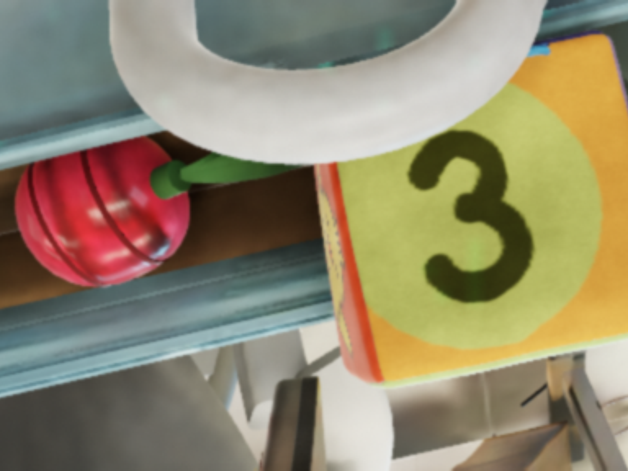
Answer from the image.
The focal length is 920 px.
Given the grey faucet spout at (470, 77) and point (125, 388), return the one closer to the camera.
Closer: the grey faucet spout at (470, 77)
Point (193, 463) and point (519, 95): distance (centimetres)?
approx 33.6 centimetres
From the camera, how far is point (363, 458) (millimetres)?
Estimated at 577 millimetres.
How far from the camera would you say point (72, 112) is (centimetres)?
I'd estimate 24.6 centimetres.
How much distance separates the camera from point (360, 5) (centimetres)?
Close to 25.8 centimetres.
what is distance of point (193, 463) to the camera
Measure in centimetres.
I'd estimate 49.7 centimetres.
